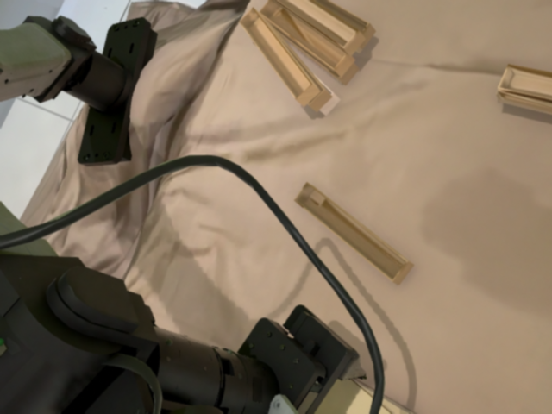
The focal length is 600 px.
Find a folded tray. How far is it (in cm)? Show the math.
Pixel: (325, 18)
Edges: (311, 29), (326, 8)
Size in the image = √((326 − 311)² + (29 − 8)²) = 26 px
Real size ≈ 2.4 cm
Distance = focal length × real size ÷ size in the image = 600 × 2.4 ÷ 26 = 55.4 cm
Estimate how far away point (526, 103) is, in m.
0.485
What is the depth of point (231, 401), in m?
0.354
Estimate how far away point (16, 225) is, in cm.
31.4
